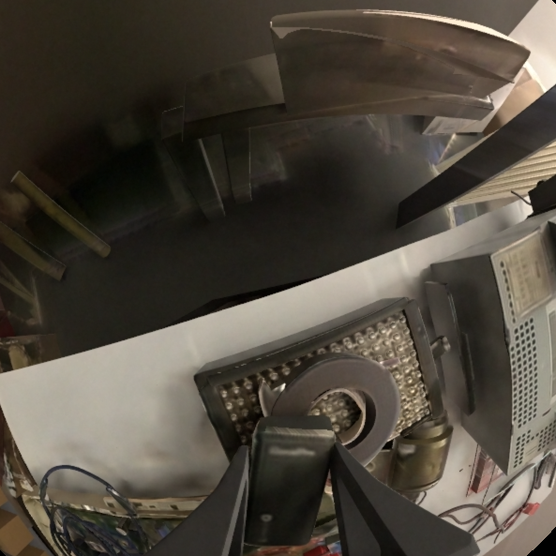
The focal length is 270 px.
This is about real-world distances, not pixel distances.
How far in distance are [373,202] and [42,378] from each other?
74.0 centimetres

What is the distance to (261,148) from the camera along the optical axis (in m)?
0.62

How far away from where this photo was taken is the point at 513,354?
118mm

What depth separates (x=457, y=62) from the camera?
0.579 ft

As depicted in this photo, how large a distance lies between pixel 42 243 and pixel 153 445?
26.06 inches

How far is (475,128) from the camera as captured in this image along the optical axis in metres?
0.67

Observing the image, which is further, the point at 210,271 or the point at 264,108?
the point at 210,271

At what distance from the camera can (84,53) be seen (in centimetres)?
22.4

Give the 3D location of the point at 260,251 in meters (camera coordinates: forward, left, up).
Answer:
(0.627, 0.042, 0.062)

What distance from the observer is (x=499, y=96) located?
0.48m

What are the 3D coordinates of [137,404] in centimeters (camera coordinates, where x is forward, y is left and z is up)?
(19.1, 11.9, -11.0)

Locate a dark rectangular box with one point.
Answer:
[283, 455]

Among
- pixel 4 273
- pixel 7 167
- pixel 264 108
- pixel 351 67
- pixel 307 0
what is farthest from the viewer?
pixel 4 273

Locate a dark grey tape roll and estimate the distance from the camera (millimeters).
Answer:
(313,378), 131 millimeters

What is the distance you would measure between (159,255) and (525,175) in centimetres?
95.8

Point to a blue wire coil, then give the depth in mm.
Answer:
[119, 496], 146 mm

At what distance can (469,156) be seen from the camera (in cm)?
36.9

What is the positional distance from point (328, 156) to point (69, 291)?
0.75m

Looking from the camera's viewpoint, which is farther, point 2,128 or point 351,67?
point 2,128

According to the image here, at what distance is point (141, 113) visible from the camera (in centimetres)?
41.7
